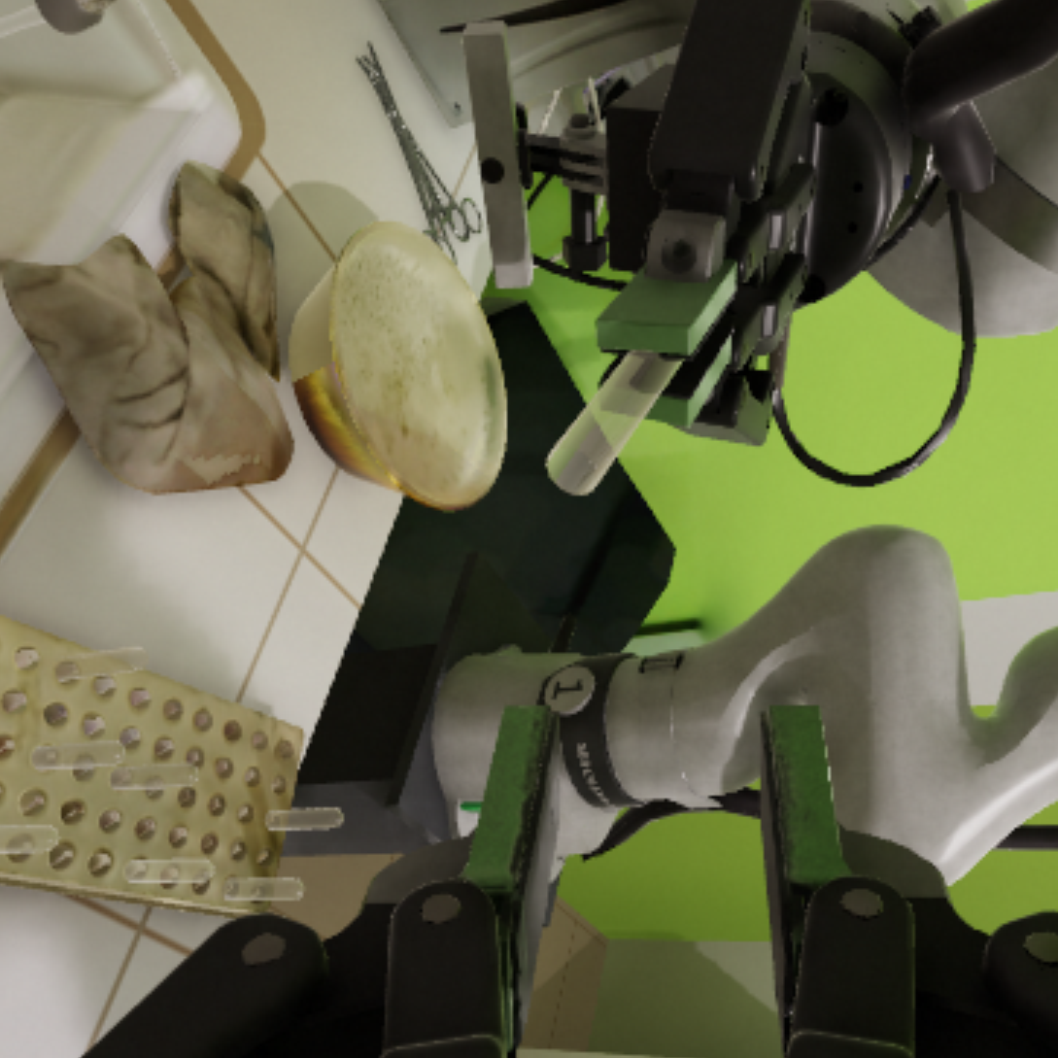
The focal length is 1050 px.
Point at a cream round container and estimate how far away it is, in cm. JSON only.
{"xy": [389, 383], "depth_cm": 72.1}
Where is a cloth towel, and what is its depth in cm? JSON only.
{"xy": [205, 342], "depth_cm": 58.8}
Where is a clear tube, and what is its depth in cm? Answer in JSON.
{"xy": [645, 368], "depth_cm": 23.3}
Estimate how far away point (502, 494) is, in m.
1.261
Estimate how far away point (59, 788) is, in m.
0.497
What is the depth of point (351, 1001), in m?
0.115
